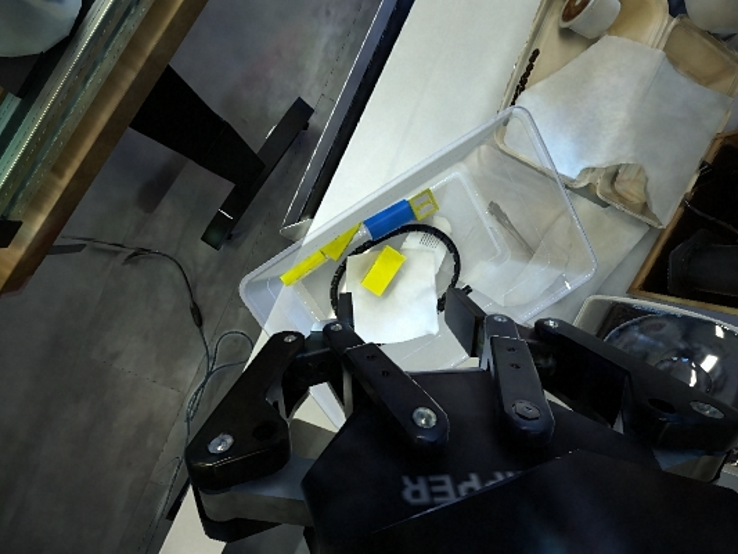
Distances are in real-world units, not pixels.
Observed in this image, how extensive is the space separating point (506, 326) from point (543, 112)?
380mm

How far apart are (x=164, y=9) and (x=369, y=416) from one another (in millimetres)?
463

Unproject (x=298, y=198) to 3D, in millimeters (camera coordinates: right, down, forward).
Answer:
(-105, -115, 429)

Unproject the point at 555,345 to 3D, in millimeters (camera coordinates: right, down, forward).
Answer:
(73, 27, 119)

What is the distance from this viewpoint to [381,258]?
373 mm

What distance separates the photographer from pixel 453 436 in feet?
0.242

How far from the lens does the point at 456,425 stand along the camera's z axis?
0.252 feet

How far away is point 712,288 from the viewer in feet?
1.318

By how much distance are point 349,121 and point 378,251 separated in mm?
194

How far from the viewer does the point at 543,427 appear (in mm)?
69

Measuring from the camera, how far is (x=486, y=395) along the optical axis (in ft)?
0.290

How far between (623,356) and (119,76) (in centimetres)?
49.2

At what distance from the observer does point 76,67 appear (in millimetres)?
283

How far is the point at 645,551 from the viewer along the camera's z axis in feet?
0.102

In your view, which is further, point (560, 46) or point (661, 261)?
point (661, 261)

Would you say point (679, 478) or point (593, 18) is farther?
point (593, 18)

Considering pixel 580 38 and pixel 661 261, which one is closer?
pixel 580 38
